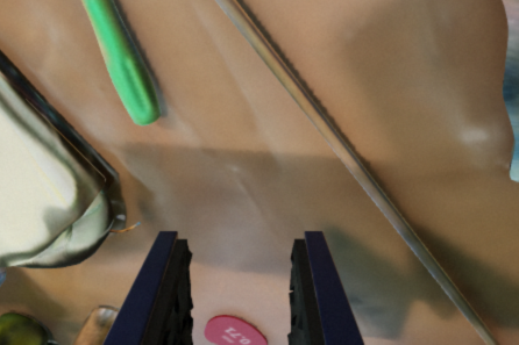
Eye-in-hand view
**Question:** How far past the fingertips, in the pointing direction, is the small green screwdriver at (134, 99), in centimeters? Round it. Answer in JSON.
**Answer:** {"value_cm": 4}

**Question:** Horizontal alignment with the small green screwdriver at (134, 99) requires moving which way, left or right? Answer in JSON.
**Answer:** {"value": "left"}

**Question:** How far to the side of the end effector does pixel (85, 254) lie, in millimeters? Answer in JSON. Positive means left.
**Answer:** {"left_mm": 56}

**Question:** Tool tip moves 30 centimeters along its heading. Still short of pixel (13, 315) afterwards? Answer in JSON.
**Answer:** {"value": false}

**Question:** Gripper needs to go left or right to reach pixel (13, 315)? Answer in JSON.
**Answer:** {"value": "left"}

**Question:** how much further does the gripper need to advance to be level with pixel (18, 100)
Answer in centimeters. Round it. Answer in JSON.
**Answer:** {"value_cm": 5}

